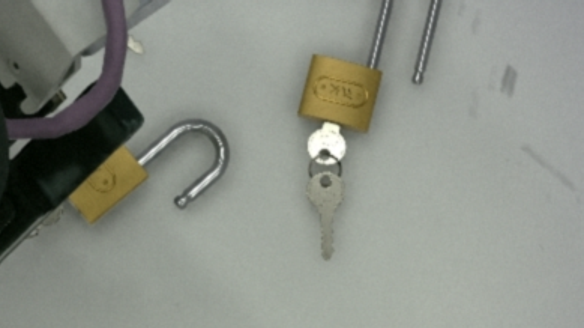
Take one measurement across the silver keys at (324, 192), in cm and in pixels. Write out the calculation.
Real size ≈ 5.5 cm
Edge pixels: (323, 257), (327, 121)
Size in the image = √((327 − 323)² + (257 − 121)²) = 136 px
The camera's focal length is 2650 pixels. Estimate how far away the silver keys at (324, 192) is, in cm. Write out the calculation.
Depth = focal length × real size ÷ size in the image = 2650 × 5.5 ÷ 136 = 107.2 cm
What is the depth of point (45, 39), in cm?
81.7
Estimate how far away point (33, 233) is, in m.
1.078
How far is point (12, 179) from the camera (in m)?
0.888
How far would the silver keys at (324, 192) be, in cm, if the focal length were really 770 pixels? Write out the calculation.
Depth = focal length × real size ÷ size in the image = 770 × 5.5 ÷ 136 = 31.1 cm
